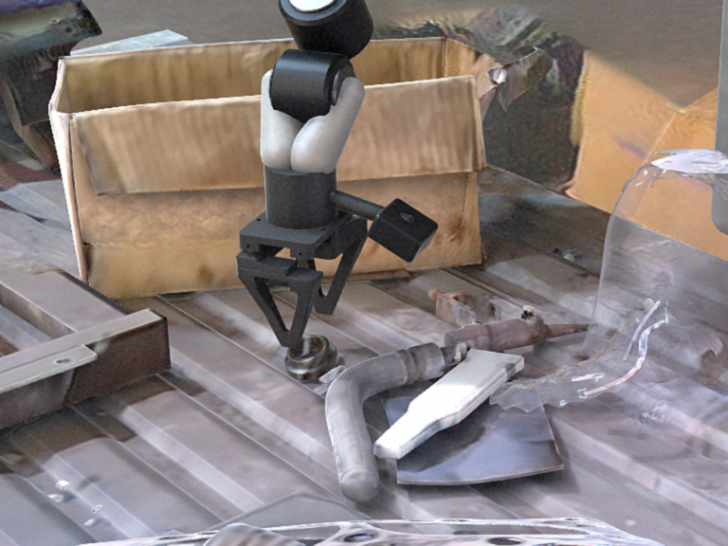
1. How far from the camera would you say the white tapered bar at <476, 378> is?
Approx. 1.41 meters.
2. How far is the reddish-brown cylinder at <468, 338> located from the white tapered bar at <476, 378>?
Approx. 0.07 meters.
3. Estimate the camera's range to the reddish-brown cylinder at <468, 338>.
Approx. 1.47 meters.
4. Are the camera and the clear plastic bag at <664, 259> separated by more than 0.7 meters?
Yep.
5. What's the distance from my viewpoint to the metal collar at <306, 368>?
Approx. 1.47 meters.
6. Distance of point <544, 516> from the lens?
Approx. 1.28 meters.
